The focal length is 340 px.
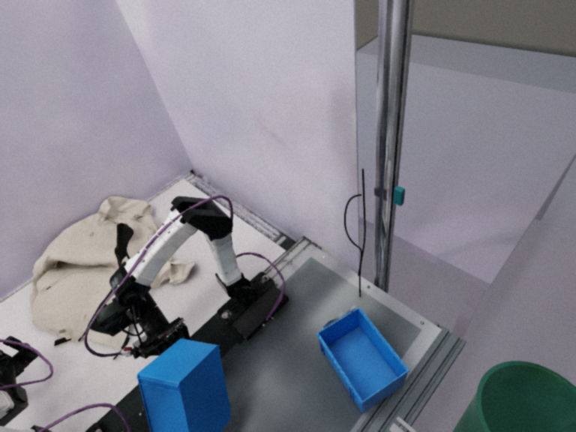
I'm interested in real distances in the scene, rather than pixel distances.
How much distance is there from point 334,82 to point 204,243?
0.850 m

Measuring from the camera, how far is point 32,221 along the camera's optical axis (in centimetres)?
129.8

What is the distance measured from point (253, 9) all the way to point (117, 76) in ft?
2.564

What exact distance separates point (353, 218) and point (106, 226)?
1.035m

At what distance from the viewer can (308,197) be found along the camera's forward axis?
1078 millimetres

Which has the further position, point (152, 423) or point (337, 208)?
point (337, 208)

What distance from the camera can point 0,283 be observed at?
1313 mm

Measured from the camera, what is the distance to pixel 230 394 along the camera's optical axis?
941 mm

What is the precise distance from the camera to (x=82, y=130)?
4.197ft

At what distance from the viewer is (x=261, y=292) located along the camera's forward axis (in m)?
1.112

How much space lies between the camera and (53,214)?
1.340 m

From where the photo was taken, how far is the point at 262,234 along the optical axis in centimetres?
132.2

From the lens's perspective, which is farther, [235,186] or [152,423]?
[235,186]

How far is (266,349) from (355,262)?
389mm

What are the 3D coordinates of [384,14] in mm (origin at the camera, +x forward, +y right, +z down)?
(533, 149, -312)

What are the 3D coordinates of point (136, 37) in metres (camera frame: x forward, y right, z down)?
(1.240, -0.545, -0.645)
